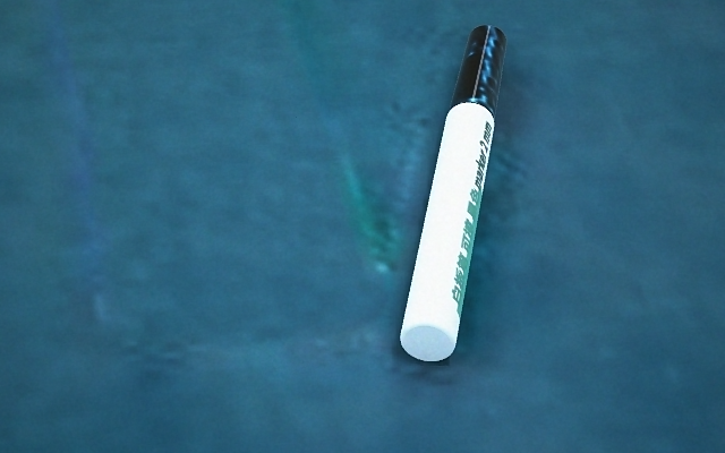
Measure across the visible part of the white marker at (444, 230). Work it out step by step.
Actual size ≈ 1.5 cm
Opposite edges: (423, 227), (474, 236)
Apparent size = √((474 − 423)² + (236 − 227)²) = 52 px
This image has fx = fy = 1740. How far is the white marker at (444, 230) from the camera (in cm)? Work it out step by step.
Distance from the camera = focal length × actual size / apparent size = 1740 × 1.5 / 52 = 50.2 cm
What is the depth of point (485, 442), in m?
0.46
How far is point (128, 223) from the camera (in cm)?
52.6
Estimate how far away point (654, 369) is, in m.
0.48
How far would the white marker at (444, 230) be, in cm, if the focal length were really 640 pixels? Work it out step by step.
Distance from the camera = focal length × actual size / apparent size = 640 × 1.5 / 52 = 18.5 cm
